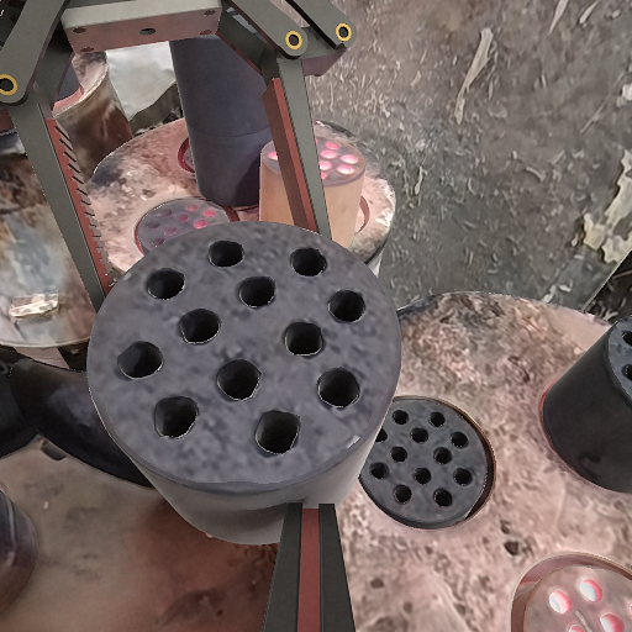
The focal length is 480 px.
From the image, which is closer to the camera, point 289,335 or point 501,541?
point 289,335

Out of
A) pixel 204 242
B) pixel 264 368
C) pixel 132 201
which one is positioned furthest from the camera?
pixel 132 201

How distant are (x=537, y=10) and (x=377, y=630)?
57.3cm

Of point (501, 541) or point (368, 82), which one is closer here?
point (501, 541)

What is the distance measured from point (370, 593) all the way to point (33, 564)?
41.99 inches

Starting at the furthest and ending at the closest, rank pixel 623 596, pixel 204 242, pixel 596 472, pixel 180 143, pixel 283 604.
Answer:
1. pixel 180 143
2. pixel 596 472
3. pixel 623 596
4. pixel 204 242
5. pixel 283 604

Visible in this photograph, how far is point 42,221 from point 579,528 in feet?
2.37

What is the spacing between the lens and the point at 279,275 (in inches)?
6.62

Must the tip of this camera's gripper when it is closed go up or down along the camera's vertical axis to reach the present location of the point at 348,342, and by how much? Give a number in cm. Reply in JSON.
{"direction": "up", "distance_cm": 5.8}

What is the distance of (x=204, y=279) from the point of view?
16.6 centimetres

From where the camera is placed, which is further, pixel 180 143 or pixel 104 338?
pixel 180 143

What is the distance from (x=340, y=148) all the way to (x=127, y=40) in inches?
12.53

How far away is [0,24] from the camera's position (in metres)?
0.17

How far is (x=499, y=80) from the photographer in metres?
0.56

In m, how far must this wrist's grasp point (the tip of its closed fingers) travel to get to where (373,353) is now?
0.06

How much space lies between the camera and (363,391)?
14.5cm

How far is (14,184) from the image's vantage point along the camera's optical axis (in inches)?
24.50

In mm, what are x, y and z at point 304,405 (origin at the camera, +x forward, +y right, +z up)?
(142, -3, -26)

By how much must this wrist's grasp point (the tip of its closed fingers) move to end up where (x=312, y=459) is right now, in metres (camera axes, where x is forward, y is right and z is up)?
(-0.010, 0.001, 0.027)

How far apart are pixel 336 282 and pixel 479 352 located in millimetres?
295

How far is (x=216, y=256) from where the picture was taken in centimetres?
18.0

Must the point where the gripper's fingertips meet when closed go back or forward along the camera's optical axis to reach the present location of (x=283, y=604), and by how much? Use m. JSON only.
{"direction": "back", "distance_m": 0.036}

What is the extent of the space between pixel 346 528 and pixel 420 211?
531 millimetres

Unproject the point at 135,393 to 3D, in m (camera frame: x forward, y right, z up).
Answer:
(0.141, -0.053, -0.023)

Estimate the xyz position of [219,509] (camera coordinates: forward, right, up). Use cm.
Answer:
(14.6, -2.9, -5.8)

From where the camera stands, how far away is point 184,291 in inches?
6.39

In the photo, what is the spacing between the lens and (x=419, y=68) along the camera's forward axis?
0.65m
